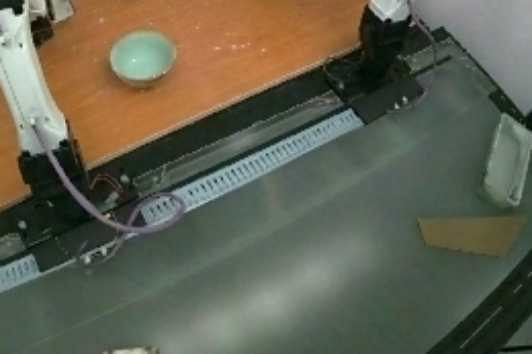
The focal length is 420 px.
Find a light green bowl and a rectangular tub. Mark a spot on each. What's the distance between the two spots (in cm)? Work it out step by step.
Light green bowl: pixel (138, 60), depth: about 78.0 cm
Rectangular tub: pixel (510, 154), depth: about 71.5 cm
Difference across the image: about 78.4 cm
Depth difference = 78.0 - 71.5 = 6.5 cm
Straight-line distance = sqrt(difference across the image^2 + depth difference^2) = sqrt(78.4^2 + 6.5^2) = 78.7 cm
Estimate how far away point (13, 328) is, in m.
0.534
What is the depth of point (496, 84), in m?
0.814
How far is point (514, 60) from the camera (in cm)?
74.7
